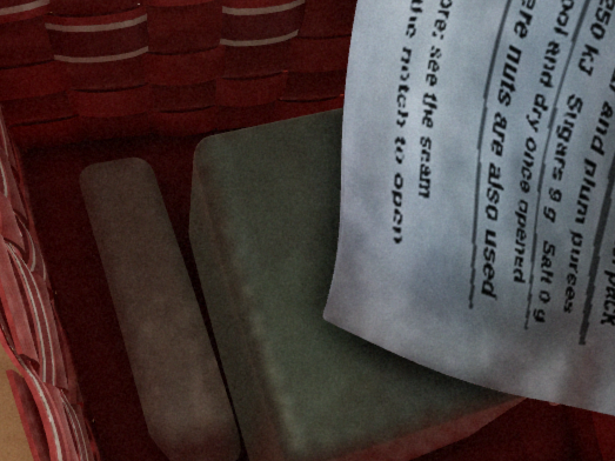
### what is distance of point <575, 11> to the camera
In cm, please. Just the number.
16

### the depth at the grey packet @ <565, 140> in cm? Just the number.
16

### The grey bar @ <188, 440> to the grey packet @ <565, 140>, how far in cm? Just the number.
9

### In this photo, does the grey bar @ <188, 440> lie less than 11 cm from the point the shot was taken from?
No

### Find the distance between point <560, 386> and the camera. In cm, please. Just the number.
15

